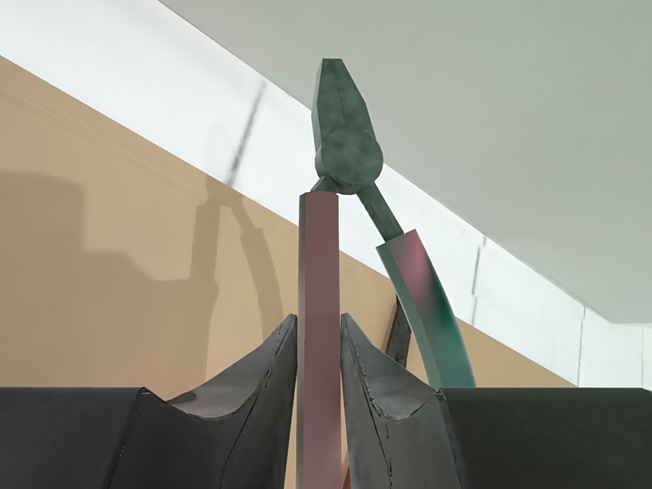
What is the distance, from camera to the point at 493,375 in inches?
17.84

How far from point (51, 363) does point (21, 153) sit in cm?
10.7

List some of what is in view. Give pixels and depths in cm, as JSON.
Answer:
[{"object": "pink-and-teal handled pliers", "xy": [440, 355], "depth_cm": 15.0}]

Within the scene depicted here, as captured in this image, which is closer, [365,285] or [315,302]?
[315,302]

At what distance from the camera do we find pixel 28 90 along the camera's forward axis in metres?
0.205

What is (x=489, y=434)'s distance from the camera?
2.9 centimetres

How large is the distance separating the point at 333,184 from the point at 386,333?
0.229 m

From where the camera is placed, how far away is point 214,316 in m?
0.257

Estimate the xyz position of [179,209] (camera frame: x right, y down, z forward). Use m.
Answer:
(-0.091, -0.022, 0.248)

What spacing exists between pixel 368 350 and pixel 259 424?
3.4 cm

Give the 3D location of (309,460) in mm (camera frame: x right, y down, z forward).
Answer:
(-5, 70, 130)

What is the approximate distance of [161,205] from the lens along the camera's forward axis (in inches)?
9.51

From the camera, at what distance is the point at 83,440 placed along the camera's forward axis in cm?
3.0

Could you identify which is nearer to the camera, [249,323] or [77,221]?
[77,221]

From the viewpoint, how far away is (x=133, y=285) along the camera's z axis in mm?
229

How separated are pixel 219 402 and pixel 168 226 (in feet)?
0.637

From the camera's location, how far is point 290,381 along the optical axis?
12.2 cm

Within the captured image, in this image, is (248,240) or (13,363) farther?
(248,240)
